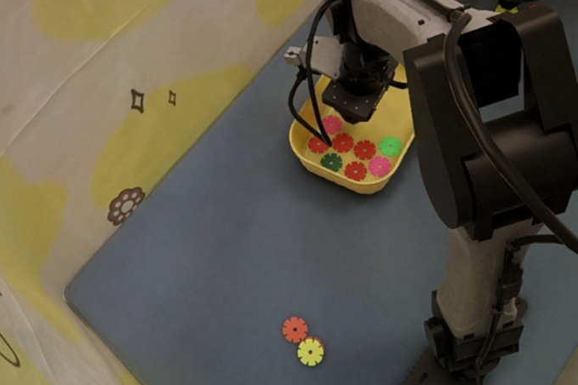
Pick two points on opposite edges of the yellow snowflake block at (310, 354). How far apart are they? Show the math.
Physical size ≈ 3.2 cm
Opposite edges: (310, 339), (310, 365)
Size in pixels = 365 − 339 = 26 px
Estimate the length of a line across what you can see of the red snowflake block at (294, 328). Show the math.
Physical size ≈ 3.3 cm
Opposite edges: (294, 317), (294, 342)
Size in pixels = 342 − 317 = 25 px
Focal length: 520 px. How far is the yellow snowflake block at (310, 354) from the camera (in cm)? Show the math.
Depth = focal length × physical size ÷ size in pixels = 520 × 3.2 ÷ 26 = 64.0 cm
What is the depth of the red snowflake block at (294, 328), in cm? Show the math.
Depth = focal length × physical size ÷ size in pixels = 520 × 3.3 ÷ 25 = 68.6 cm
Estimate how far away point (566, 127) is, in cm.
32.4
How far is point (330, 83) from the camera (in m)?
0.675
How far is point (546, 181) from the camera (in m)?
0.328
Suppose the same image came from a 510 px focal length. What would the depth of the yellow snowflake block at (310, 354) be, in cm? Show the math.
Depth = focal length × physical size ÷ size in pixels = 510 × 3.2 ÷ 26 = 62.8 cm
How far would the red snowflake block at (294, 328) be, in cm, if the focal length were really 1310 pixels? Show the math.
Depth = focal length × physical size ÷ size in pixels = 1310 × 3.3 ÷ 25 = 172.9 cm
